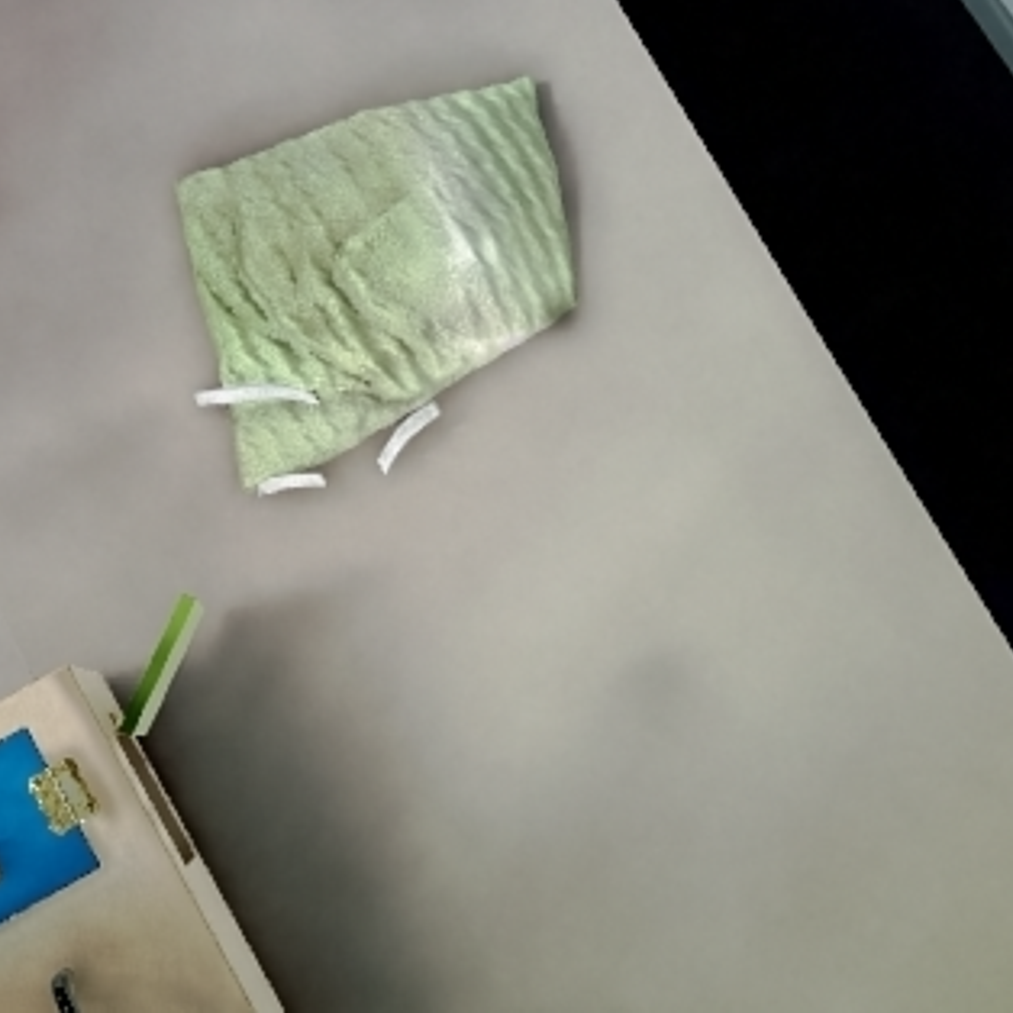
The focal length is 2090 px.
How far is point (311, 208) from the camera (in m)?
0.94
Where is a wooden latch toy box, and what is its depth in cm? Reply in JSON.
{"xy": [59, 837], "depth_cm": 80.1}
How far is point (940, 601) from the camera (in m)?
0.95
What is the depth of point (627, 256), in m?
0.97
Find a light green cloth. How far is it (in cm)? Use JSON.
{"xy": [317, 253], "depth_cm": 94.2}
